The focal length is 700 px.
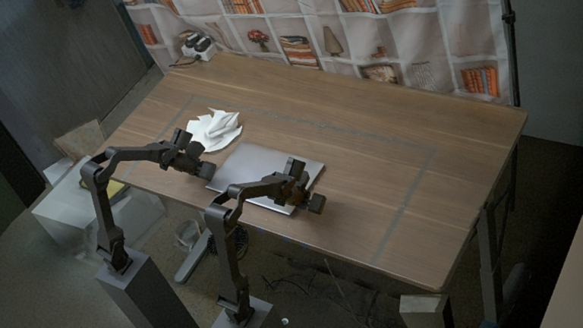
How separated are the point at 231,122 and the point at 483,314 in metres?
1.270

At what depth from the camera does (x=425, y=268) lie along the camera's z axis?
79.33 inches

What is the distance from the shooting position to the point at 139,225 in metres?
3.551

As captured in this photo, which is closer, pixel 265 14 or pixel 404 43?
pixel 404 43

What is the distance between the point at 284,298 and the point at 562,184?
1343 millimetres

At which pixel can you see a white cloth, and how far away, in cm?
[217,137], 257.4 cm

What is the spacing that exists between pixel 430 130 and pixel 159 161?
2.985ft

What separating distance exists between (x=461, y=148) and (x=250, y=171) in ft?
2.352

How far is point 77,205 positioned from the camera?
11.178ft

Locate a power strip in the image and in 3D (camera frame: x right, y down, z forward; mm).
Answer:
(201, 45), at (-377, -498, 2935)

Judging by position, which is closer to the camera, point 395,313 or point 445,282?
point 445,282

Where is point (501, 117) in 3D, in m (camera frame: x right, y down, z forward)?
(0.698, -0.155, 2.328)

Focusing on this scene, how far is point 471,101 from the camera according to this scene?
2.413 meters

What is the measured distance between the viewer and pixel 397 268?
80.29 inches

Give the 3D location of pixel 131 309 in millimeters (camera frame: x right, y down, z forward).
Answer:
(-545, 496, 2388)

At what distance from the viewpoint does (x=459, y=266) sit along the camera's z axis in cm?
299.3

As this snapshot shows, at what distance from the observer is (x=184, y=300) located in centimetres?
324.7

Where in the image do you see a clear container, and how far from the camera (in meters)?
(187, 228), 3.515 meters

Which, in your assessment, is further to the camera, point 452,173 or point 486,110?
point 486,110

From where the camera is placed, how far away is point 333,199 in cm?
227.7
